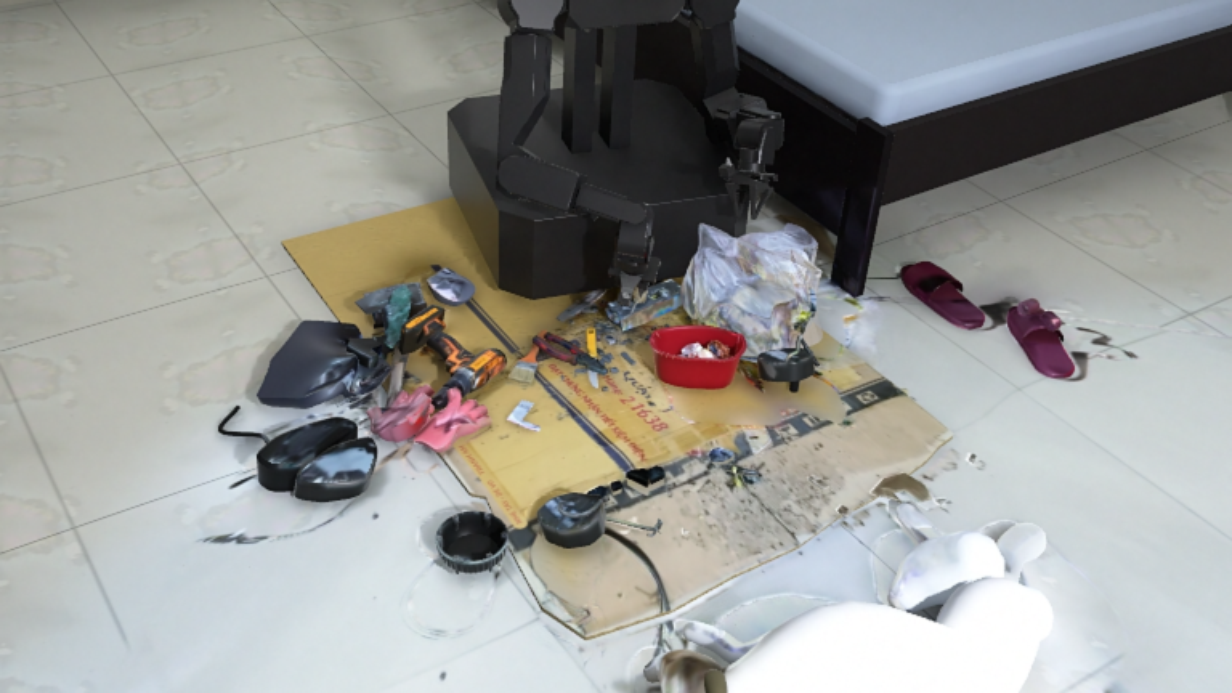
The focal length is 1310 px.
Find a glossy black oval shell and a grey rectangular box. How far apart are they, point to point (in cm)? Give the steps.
Glossy black oval shell: pixel (360, 457), depth ≈ 249.0 cm
Grey rectangular box: pixel (660, 305), depth ≈ 295.7 cm
Gap in the image plane ≈ 65.8 cm
Depth gap = 295.7 − 249.0 = 46.7 cm
Total distance = √(gap in the image plane² + depth gap²) = √(65.8² + 46.7²) = 80.7 cm
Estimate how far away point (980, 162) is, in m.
3.13
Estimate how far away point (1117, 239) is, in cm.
335.9
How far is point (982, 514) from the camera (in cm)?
251.5
